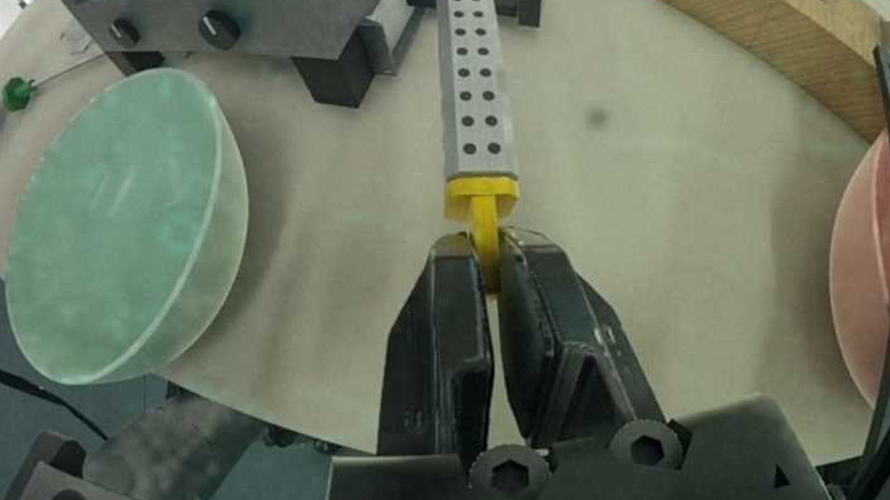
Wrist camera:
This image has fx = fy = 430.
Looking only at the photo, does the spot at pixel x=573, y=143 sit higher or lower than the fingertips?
higher

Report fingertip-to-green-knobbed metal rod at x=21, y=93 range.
424 mm

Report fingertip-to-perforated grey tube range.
37 mm

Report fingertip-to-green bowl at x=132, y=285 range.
167 mm

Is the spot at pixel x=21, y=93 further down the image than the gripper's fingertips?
no

